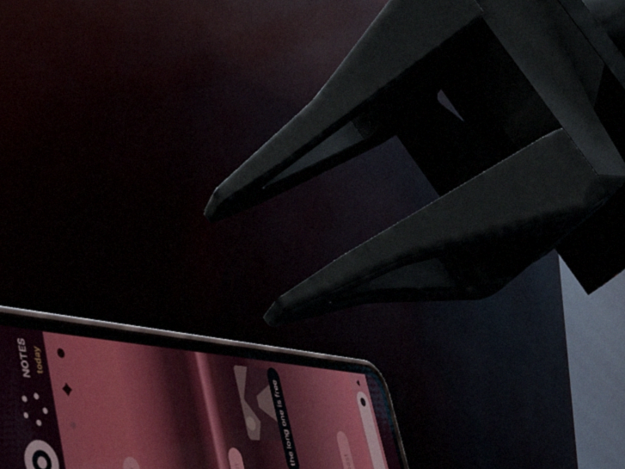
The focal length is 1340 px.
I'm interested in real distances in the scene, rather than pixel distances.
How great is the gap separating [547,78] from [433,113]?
46 mm

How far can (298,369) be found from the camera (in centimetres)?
35.8

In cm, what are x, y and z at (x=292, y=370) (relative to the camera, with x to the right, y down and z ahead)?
(-0.5, 3.6, 35.5)

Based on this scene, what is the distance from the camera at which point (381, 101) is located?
0.349m

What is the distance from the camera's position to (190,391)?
1.034 feet

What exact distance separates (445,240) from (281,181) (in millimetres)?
46

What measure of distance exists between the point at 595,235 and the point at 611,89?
4.9 cm

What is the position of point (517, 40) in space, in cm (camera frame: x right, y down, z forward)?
(5.0, -4.7, 32.4)

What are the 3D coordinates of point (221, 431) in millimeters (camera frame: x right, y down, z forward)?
(-22, 47, 319)

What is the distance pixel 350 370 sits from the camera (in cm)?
38.0

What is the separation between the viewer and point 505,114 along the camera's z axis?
1.090ft

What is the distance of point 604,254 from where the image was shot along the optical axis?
362 mm

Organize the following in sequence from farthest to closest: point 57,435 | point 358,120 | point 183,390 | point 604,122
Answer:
point 358,120 > point 604,122 > point 183,390 > point 57,435

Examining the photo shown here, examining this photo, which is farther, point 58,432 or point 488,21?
point 488,21

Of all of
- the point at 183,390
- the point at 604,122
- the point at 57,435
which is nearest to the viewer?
the point at 57,435

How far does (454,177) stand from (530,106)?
48mm

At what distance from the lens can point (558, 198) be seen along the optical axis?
31.1 cm

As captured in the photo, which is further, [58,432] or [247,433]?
[247,433]

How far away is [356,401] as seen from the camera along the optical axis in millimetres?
376

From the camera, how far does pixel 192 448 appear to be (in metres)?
0.308

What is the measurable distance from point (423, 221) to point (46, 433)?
0.099 meters

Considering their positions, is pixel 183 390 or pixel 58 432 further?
pixel 183 390

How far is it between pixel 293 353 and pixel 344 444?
2.9 centimetres
